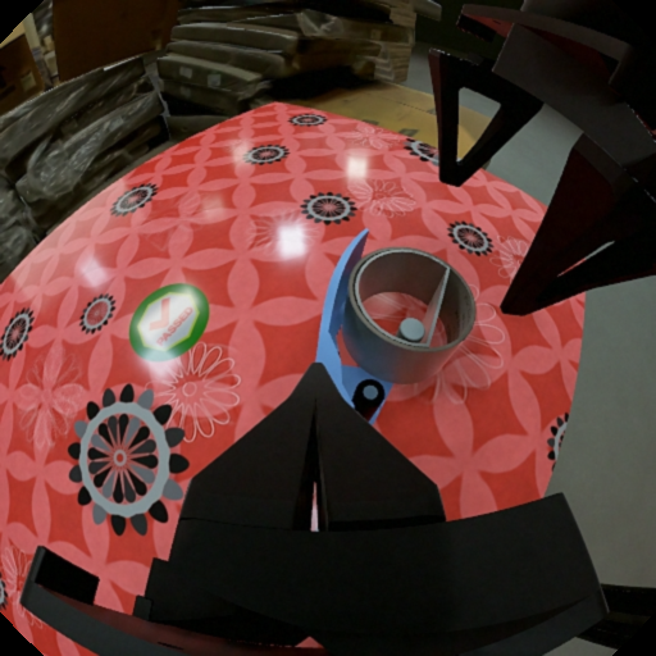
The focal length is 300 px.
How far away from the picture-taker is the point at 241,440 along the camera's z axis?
0.185 ft

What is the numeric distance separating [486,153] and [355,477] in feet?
0.569

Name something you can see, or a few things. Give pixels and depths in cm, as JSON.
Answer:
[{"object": "blue tape dispenser", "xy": [408, 270], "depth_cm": 20.8}, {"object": "grey hollow cylinder", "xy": [405, 370], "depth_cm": 17.4}]

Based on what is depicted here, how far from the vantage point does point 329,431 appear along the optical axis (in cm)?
6.2

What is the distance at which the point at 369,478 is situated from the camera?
46 mm

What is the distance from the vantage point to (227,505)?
38 millimetres

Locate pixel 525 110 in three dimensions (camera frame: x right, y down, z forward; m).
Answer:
(0.107, -0.118, 0.106)

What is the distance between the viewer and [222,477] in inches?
1.74

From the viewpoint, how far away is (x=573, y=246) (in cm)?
5.5

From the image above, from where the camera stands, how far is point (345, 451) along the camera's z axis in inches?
2.15

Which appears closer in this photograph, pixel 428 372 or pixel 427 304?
pixel 428 372

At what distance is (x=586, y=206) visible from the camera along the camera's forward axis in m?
0.045

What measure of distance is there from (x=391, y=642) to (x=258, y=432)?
0.048m

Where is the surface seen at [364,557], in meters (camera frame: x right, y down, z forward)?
(0.005, 0.033, 0.034)

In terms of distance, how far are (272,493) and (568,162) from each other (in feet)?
0.302

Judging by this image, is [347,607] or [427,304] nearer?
[347,607]

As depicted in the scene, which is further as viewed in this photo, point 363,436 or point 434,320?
point 434,320

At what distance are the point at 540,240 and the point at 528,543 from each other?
77 mm
